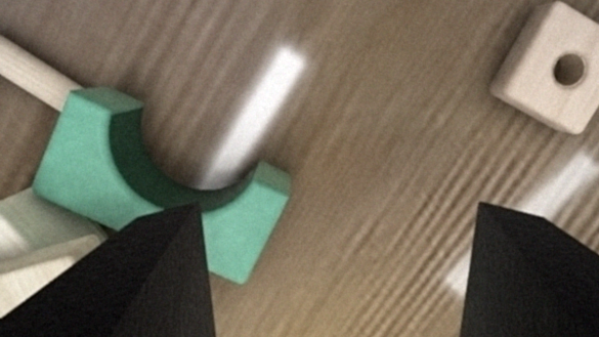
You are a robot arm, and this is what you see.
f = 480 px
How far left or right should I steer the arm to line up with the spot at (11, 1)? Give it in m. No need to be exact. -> left: 0.09 metres
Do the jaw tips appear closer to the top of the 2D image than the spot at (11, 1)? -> no
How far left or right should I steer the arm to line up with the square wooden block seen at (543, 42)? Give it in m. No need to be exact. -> right: 0.06 metres
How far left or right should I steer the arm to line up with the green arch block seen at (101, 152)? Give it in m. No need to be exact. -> left: 0.06 metres
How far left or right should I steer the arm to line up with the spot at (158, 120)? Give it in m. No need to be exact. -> left: 0.05 metres
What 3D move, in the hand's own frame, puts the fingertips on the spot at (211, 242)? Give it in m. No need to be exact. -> left: 0.03 metres, down: 0.02 metres, forward: 0.05 metres
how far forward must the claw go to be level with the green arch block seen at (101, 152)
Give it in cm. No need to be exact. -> 5 centimetres
